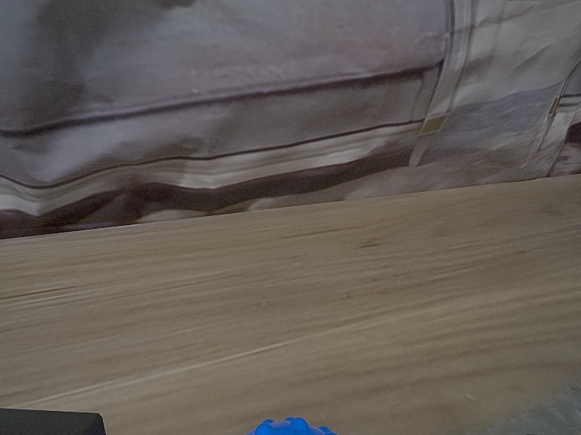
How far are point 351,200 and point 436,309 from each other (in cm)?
17.3

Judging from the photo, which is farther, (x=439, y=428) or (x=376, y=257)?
(x=376, y=257)

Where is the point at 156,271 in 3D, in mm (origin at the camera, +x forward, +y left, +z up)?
(269, 103, -42)

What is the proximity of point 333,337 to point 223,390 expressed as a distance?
0.07 m

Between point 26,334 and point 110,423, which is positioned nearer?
point 110,423

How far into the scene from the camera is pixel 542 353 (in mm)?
225

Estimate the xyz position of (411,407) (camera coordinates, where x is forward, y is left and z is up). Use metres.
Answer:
(0.187, -0.065, -0.102)

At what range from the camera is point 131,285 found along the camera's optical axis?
253mm

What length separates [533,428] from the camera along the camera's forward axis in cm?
18.1

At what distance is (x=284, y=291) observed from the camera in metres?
0.26

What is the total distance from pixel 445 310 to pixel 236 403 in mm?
160

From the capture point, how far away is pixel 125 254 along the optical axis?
0.933ft

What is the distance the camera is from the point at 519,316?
25.2cm

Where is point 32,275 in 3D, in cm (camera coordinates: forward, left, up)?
(25.6, 18.9, -4.2)

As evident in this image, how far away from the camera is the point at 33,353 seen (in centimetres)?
20.0

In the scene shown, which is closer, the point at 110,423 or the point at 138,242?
the point at 110,423

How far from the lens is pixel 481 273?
0.965 ft

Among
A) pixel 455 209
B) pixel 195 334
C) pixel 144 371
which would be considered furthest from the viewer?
pixel 455 209

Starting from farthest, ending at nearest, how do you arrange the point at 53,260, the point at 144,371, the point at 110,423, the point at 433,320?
the point at 53,260 > the point at 433,320 > the point at 144,371 > the point at 110,423

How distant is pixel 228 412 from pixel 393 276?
0.540 ft

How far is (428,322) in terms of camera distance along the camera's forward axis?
0.24 metres

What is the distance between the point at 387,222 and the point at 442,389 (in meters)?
0.19

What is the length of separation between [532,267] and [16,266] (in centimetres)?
42.2
